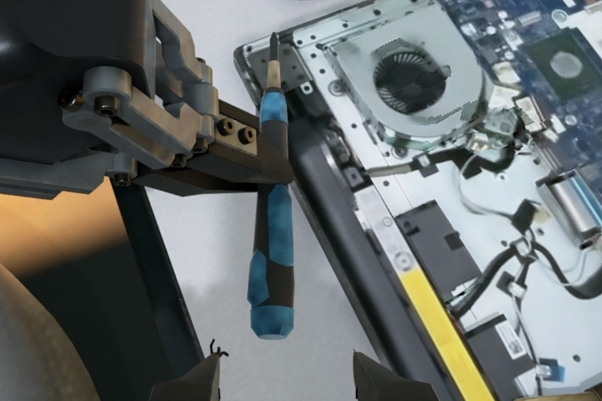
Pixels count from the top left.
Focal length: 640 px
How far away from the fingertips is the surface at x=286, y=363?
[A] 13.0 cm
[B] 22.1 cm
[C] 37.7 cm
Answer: A
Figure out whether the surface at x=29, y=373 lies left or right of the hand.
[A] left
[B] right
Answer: A
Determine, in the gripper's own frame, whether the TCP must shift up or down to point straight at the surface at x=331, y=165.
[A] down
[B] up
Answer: B
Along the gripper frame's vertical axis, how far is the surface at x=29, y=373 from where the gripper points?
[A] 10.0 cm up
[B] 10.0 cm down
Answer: B
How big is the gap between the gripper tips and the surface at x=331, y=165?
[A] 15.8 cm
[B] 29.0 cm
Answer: A
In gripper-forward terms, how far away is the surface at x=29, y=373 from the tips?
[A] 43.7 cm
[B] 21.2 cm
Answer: B
